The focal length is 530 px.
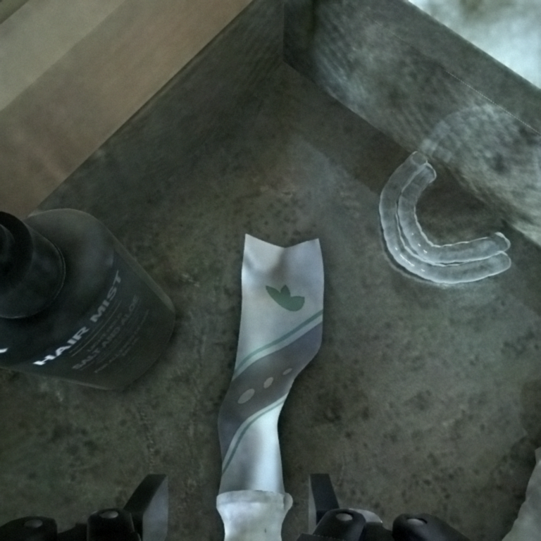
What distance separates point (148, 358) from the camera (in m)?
0.27

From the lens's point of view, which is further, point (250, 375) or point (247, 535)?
point (250, 375)

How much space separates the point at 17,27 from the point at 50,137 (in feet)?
0.13

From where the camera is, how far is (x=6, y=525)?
0.14m

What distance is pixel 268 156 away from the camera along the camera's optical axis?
316 mm

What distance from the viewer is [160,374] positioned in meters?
0.28

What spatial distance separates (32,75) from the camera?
0.579ft

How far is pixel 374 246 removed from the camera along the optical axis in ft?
0.98

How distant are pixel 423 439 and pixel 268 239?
13.5cm

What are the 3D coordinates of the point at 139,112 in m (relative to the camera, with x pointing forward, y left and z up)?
(0.243, 0.060, 0.073)

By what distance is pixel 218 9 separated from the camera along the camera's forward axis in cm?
23.4

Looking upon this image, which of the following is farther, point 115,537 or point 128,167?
point 128,167

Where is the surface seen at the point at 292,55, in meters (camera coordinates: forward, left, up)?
(0.322, -0.014, 0.131)

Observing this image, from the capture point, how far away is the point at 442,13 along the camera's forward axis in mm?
248

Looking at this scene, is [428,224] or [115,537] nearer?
[115,537]

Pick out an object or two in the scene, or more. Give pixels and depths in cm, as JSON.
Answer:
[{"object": "white toothpaste tube", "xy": [272, 354], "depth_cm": 27.1}, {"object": "clear dental retainer", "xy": [390, 217], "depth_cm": 29.3}]

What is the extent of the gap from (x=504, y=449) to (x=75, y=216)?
23.5cm

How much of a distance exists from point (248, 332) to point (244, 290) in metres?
0.02
